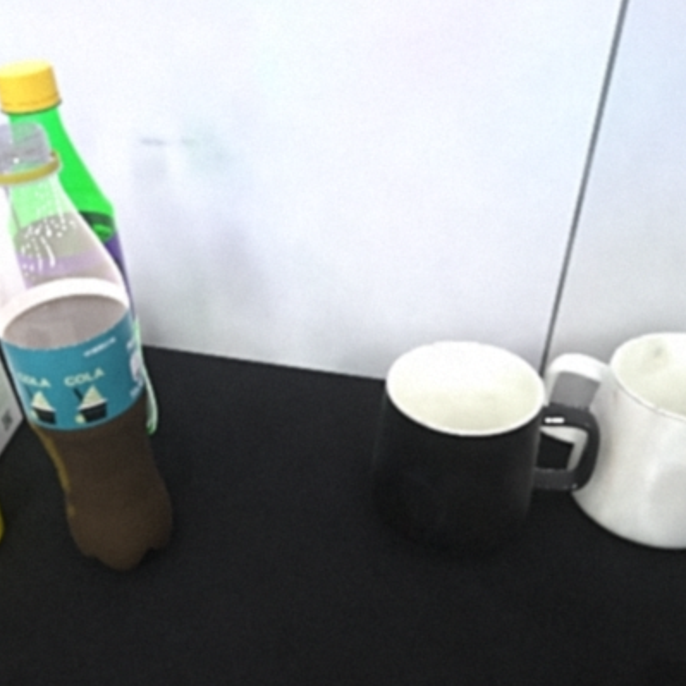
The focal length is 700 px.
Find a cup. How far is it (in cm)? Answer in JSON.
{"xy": [473, 416], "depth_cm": 44.2}
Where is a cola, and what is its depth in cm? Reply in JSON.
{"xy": [97, 389], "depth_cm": 32.5}
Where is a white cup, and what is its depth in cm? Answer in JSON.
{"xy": [657, 446], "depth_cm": 36.1}
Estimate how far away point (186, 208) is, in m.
0.504
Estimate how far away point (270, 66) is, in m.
0.421
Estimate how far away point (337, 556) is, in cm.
41.2
